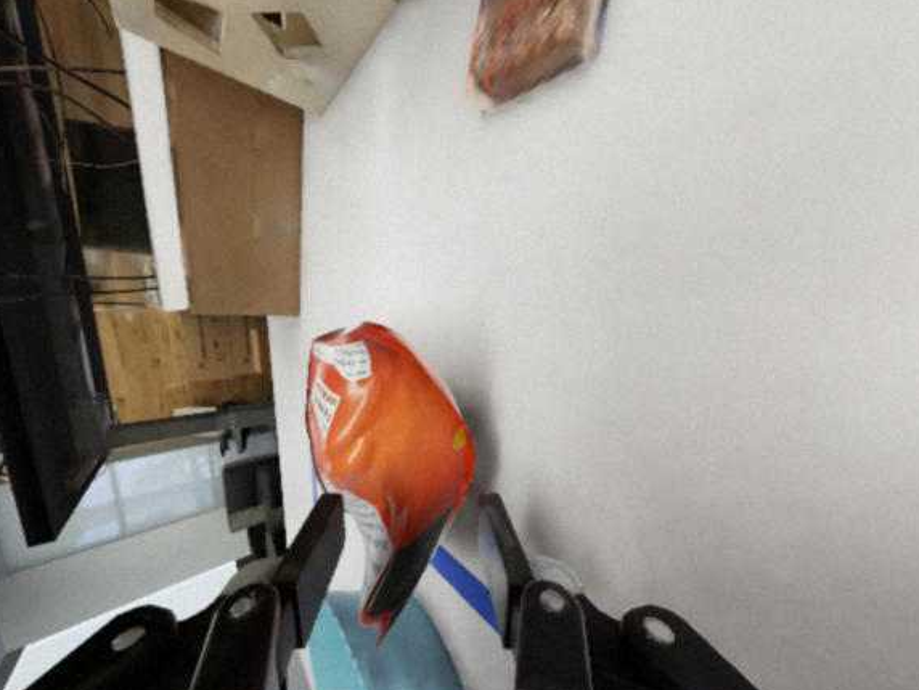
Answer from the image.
Input: find the forward offset of the spot at pixel x=516, y=343 from the fingertips along the gripper's axis
Output: approximately 4.4 cm
Input: Should the hand be moved left or right to match up with the spot at pixel x=667, y=193?
Output: right
Input: Is the gripper lined up with the red snack bag at x=418, y=455 to within 3 cm? (yes/no)
Output: yes
Input: Sideways adjustment for the spot at pixel x=590, y=208?
Output: right by 6.7 cm
Input: So if I just push forward from here, do I pass within 3 cm of the spot at pixel x=516, y=343? (yes/no)
Output: no
Input: What's the approach-axis offset to the red snack bag at x=418, y=455 from the fingertips?
Output: approximately 2.1 cm
